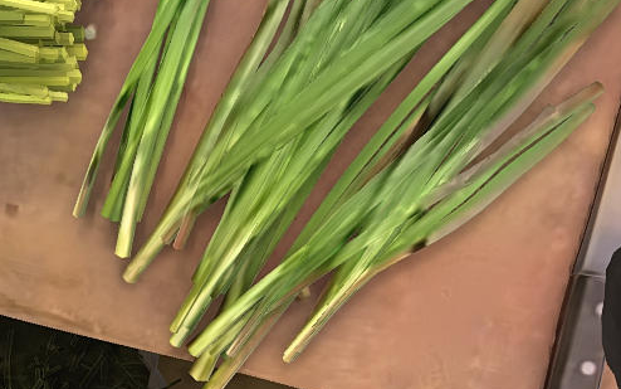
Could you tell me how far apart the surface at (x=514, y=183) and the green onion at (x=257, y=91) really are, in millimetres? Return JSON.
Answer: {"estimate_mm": 148}
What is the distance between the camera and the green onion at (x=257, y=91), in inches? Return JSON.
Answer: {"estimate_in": 13.0}
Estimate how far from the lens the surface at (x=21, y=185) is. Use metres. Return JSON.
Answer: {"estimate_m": 0.325}
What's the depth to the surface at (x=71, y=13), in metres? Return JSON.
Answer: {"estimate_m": 0.278}
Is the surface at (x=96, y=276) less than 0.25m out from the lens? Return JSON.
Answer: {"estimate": false}
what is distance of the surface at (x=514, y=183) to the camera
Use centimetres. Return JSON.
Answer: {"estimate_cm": 35.6}
